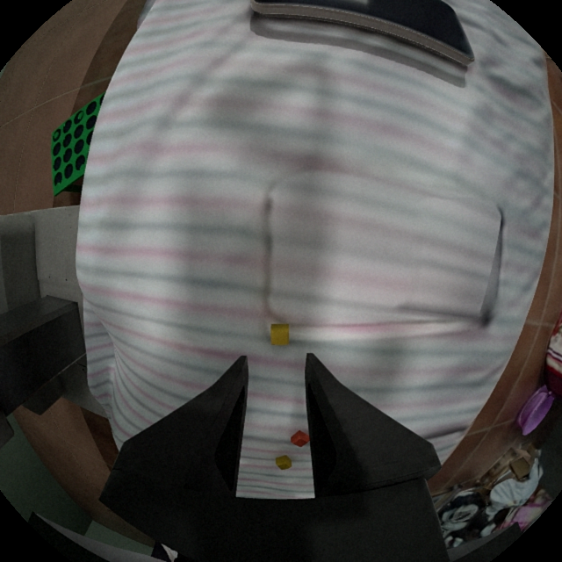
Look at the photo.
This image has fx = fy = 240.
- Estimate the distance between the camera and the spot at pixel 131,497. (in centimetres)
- Roughly 2.8 centimeters from the viewpoint.
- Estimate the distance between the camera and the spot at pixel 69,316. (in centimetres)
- Roughly 33.6 centimeters from the viewpoint.
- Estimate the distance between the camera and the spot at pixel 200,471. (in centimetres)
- Roughly 4.2 centimeters from the viewpoint.
